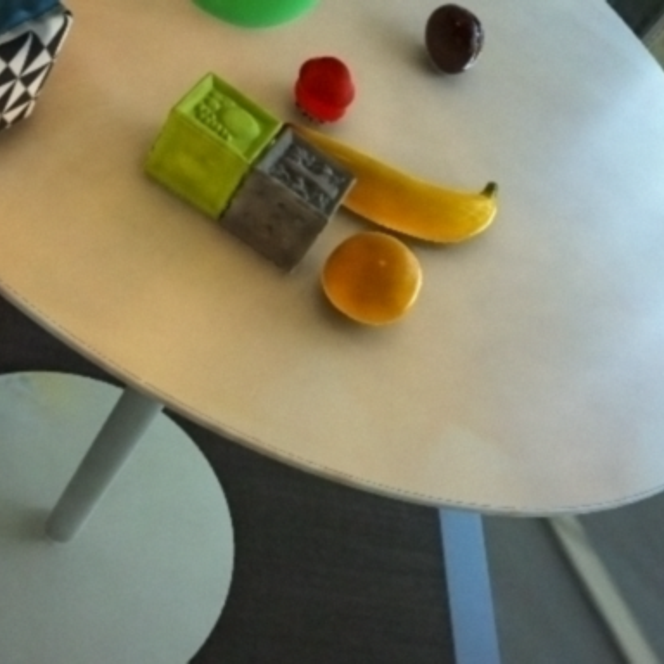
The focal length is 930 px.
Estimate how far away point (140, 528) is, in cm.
158.6
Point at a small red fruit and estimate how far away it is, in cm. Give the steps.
Pixel: (317, 95)
Edges: (324, 57), (324, 122)
Size in the image = 122 − 57 = 65 px
Real size ≈ 4.6 cm
Distance from the camera = focal length × real size ÷ size in the image = 930 × 4.6 ÷ 65 = 65.8 cm
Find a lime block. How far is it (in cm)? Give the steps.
Pixel: (222, 134)
Edges: (175, 193), (243, 94)
Size in the image = √((243 − 175)² + (193 − 94)²) = 120 px
Real size ≈ 7.5 cm
Distance from the camera = focal length × real size ÷ size in the image = 930 × 7.5 ÷ 120 = 58.1 cm
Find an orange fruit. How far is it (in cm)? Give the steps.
Pixel: (350, 272)
Edges: (339, 244), (406, 311)
Size in the image = √((406 − 339)² + (311 − 244)²) = 95 px
Real size ≈ 5.8 cm
Distance from the camera = focal length × real size ÷ size in the image = 930 × 5.8 ÷ 95 = 56.8 cm
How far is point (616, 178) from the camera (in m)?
0.893
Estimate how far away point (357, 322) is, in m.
0.592
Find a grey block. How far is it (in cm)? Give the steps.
Pixel: (319, 184)
Edges: (253, 248), (321, 150)
Size in the image = √((321 − 253)² + (248 − 150)²) = 119 px
Real size ≈ 7.5 cm
Distance from the camera = focal length × real size ÷ size in the image = 930 × 7.5 ÷ 119 = 58.6 cm
